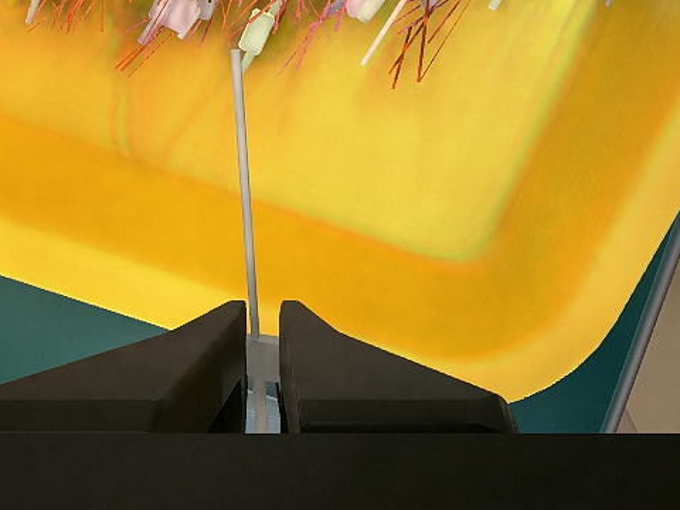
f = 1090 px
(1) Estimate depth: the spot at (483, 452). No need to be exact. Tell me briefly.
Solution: 9 cm.
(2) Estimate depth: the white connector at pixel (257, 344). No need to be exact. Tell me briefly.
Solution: 17 cm.
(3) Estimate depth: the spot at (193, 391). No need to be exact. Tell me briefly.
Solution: 11 cm.
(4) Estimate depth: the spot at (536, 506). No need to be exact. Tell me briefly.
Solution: 9 cm.
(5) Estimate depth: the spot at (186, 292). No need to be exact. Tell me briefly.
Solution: 23 cm.
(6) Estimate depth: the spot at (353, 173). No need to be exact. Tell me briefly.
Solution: 25 cm.
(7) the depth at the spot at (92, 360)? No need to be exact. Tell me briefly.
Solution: I'd estimate 12 cm.
